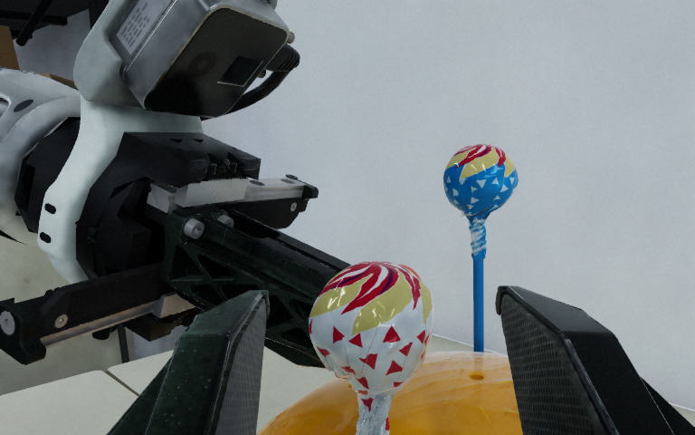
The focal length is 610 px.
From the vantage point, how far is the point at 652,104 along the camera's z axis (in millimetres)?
660

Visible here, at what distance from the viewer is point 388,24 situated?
931mm

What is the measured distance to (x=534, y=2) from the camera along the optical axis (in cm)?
74.9

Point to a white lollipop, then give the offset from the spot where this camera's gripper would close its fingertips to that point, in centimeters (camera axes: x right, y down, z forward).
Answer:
(353, 335), offset (-0.6, 0.6, -0.4)

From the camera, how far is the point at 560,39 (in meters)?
0.729

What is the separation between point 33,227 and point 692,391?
0.686 meters

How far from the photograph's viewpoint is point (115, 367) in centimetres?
80.2

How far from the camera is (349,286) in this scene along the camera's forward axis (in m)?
0.114

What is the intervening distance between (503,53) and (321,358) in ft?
2.436

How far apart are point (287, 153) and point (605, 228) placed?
2.053 feet

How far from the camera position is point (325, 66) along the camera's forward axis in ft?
3.447

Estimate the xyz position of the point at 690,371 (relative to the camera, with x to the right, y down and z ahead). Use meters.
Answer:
(0.372, 0.166, 0.659)

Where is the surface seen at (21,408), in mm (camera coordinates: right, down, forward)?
(-368, 215, 685)

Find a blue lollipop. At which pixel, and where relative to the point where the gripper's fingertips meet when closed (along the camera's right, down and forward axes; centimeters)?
(490, 177), offset (4.0, -2.9, 8.5)

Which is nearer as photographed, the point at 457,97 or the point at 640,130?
the point at 640,130

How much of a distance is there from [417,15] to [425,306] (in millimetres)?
837

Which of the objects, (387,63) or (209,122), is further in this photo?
(209,122)

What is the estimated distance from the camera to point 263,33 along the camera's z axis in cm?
18.7

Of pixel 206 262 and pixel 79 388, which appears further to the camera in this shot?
pixel 79 388
